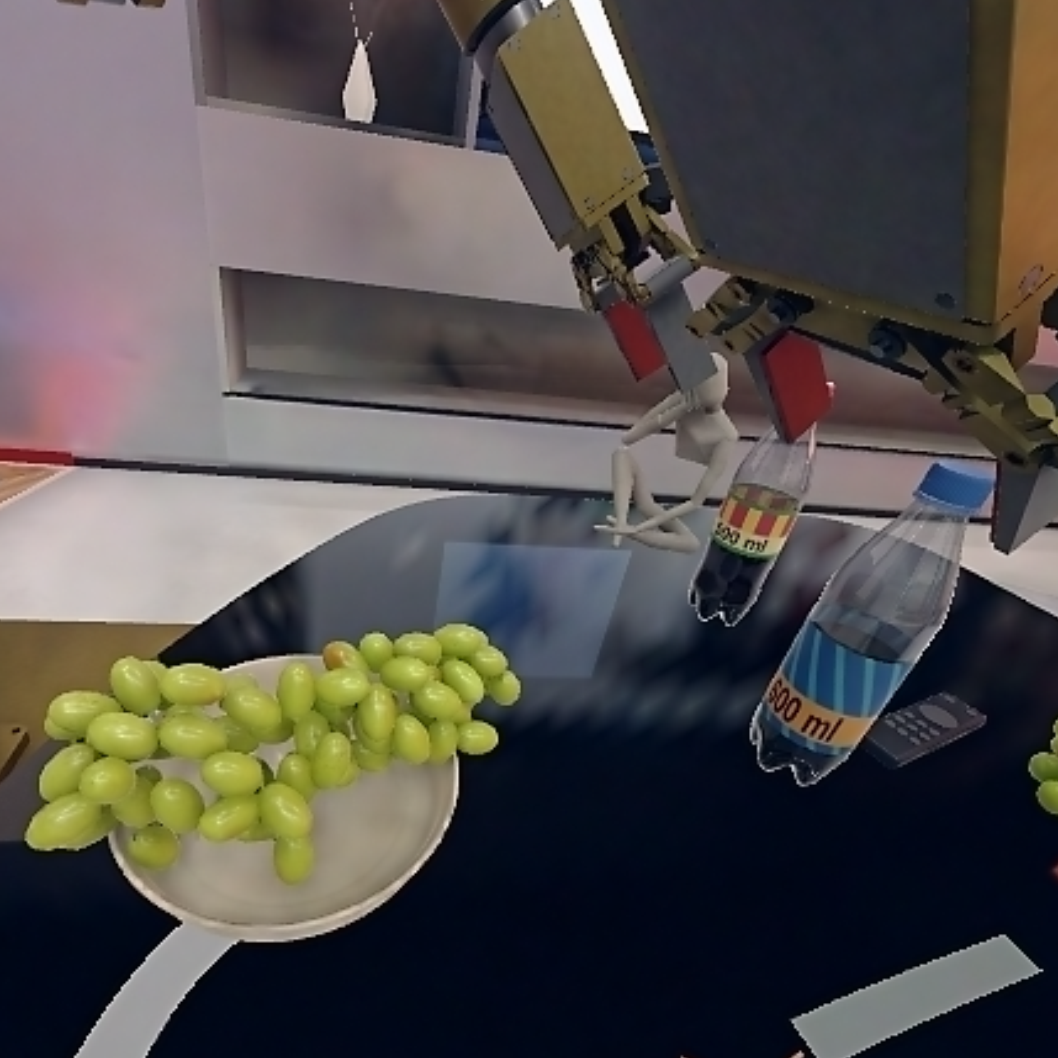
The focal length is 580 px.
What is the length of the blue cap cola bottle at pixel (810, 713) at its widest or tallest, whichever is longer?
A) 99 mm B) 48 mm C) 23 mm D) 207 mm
D) 207 mm
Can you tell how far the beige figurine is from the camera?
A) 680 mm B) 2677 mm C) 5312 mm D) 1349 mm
A) 680 mm
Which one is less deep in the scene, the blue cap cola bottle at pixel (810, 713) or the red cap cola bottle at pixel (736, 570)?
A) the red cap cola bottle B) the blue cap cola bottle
B) the blue cap cola bottle
